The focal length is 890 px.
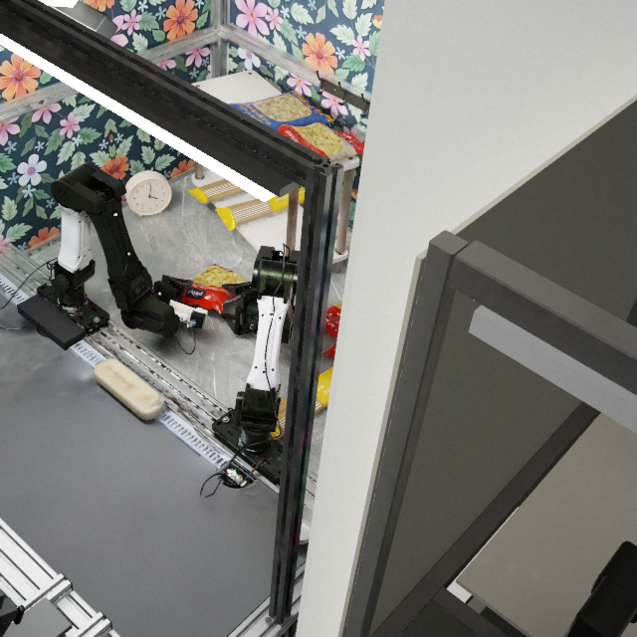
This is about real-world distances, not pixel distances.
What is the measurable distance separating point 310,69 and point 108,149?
23.44 inches

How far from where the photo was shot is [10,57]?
206.7cm

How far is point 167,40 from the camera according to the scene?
2413 mm

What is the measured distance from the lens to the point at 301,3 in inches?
89.72

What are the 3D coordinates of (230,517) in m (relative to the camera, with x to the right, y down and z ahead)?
(-0.177, 0.398, 1.793)

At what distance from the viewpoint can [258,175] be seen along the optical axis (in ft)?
3.355

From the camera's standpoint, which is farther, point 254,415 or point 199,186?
point 199,186

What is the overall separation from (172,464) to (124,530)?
0.600 feet

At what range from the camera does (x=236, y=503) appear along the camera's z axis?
1.819 m

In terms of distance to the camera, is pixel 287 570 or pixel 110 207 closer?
pixel 287 570

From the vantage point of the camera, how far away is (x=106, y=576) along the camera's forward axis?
5.490ft

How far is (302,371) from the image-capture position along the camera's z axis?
3.869 feet

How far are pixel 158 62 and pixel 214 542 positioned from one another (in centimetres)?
130.3

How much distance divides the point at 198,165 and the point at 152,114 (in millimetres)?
1403

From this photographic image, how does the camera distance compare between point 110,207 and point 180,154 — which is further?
point 180,154

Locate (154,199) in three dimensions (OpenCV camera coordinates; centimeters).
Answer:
(-45.0, -32.7, 245.8)

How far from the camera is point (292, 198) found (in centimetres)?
210.1
